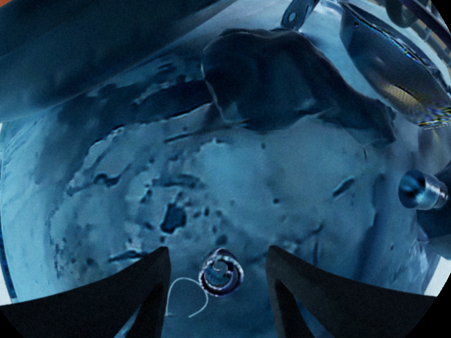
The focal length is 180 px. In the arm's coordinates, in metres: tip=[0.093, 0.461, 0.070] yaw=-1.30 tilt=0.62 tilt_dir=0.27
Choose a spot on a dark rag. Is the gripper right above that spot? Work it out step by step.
Dark rag: at (266, 64)
Going straight down, the gripper lands at: (218, 258)
Gap right in the picture ≈ 0.035 m
Gap up in the picture ≈ 0.119 m
Picture right, in the arm's axes = (cos(yaw), sin(yaw)) = (cos(-1.30), sin(-1.30)) = (0.267, -0.964)
Picture up, in the arm's axes = (-sin(yaw), cos(yaw)) = (0.964, 0.267)
Move = gap right × picture right + gap up × picture up = 0.035 × (0.267, -0.964) + 0.119 × (0.964, 0.267) = (0.124, -0.002) m
Goal = tip + move = (0.093, 0.461) + (0.124, -0.002) = (0.217, 0.459) m
Distance to move = √(0.124² + (-0.002)²) = 0.124 m
Lined up (within 0.02 m)? 0.124 ≥ 0.02, so no
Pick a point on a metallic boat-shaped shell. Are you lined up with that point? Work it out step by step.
Metallic boat-shaped shell: at (379, 56)
Going straight down, the gripper lands at: (218, 258)
Gap right in the picture ≈ 0.163 m
Gap up in the picture ≈ 0.146 m
Picture right, in the arm's axes = (cos(yaw), sin(yaw)) = (cos(-1.30), sin(-1.30)) = (0.267, -0.964)
Picture up, in the arm's axes = (-sin(yaw), cos(yaw)) = (0.964, 0.267)
Move = gap right × picture right + gap up × picture up = 0.163 × (0.267, -0.964) + 0.146 × (0.964, 0.267) = (0.184, -0.118) m
Goal = tip + move = (0.093, 0.461) + (0.184, -0.118) = (0.277, 0.343) m
Distance to move = √(0.184² + (-0.118)²) = 0.219 m
Lined up (within 0.02 m)? 0.219 ≥ 0.02, so no
